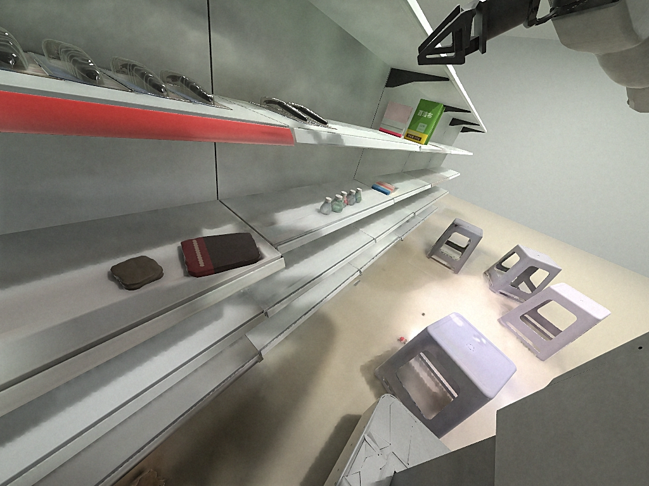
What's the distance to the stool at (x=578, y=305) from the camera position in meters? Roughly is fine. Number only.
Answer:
1.33
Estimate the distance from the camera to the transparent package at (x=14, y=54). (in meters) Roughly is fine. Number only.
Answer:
0.22
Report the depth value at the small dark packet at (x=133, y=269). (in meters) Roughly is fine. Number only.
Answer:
0.38
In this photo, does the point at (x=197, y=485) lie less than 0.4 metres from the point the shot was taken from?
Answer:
No
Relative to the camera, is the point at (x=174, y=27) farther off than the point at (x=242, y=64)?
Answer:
No
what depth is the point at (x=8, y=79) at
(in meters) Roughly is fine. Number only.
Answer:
0.19
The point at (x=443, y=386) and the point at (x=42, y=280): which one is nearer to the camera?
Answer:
point at (x=42, y=280)
